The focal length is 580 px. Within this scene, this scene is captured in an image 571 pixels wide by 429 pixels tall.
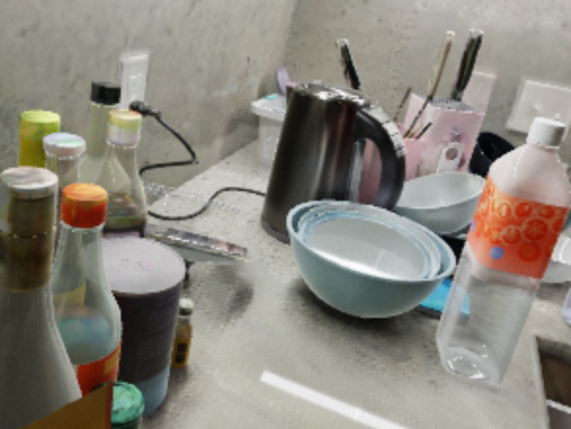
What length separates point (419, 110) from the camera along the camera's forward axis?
3.321ft

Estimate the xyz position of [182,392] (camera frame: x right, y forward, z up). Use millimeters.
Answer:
(-105, 583, -175)

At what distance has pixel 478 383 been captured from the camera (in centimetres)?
70.8

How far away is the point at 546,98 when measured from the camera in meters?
1.306

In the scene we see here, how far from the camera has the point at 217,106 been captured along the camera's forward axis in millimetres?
1111

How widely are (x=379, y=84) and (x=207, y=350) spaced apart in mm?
937

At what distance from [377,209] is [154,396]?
0.444 metres

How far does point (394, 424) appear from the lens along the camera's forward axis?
2.013 ft

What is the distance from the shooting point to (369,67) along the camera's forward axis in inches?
54.94

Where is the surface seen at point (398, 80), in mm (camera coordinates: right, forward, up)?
(264, 1387, 322)

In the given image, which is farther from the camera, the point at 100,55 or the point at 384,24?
the point at 384,24

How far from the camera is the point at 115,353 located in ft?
1.369

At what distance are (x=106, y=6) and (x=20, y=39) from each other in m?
0.149

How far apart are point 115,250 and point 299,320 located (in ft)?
0.953

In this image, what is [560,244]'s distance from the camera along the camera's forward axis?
3.422 feet
